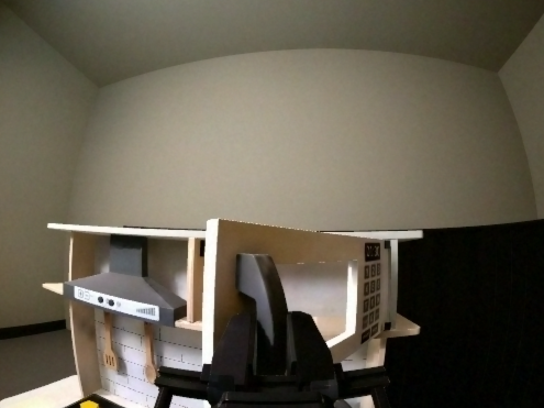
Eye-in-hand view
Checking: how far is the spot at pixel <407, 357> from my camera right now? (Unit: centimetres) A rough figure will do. It's about 96 cm away.
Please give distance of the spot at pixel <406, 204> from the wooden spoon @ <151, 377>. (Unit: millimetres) My estimate is 1731 mm.
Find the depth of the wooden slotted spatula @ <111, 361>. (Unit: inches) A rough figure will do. Maybe 16 in.
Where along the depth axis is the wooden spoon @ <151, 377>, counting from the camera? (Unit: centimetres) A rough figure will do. About 39 cm.
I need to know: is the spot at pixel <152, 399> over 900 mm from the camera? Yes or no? No.
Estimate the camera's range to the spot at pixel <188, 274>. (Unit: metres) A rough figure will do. The camera is 0.34 m from the spot at pixel <188, 274>.
